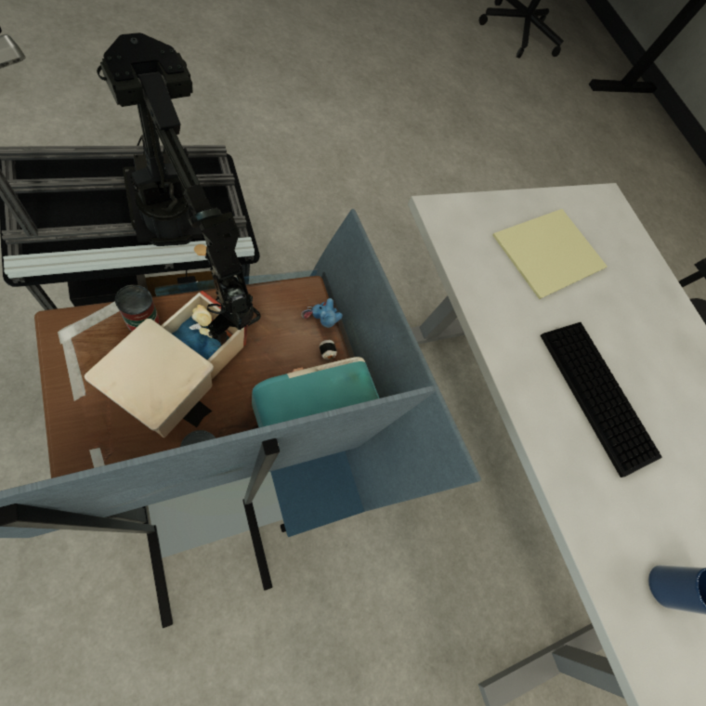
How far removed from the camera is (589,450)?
889mm

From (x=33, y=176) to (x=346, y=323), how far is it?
780mm

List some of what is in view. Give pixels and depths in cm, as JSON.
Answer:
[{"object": "cream box", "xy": [159, 373], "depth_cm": 65.3}, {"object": "computer keyboard", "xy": [566, 346], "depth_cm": 97.3}, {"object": "blue mug", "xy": [684, 587], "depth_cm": 72.5}]

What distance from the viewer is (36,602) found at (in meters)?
1.011

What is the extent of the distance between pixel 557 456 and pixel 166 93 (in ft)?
3.097

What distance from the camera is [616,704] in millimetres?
1346

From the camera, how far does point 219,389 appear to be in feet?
2.534

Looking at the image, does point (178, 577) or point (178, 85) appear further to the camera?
point (178, 577)

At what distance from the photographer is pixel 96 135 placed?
1.769 meters

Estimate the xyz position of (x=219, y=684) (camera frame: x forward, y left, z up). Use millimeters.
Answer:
(1049, 394, -978)

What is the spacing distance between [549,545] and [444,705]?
27.42 inches

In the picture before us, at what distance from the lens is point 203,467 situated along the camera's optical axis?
567mm

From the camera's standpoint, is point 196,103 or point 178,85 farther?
point 196,103

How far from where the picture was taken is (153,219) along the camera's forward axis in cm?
79.9

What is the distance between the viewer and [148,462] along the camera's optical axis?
434 millimetres

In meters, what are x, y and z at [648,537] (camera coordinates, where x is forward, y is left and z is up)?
(0.836, -0.618, -0.394)

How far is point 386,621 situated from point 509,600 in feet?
1.575
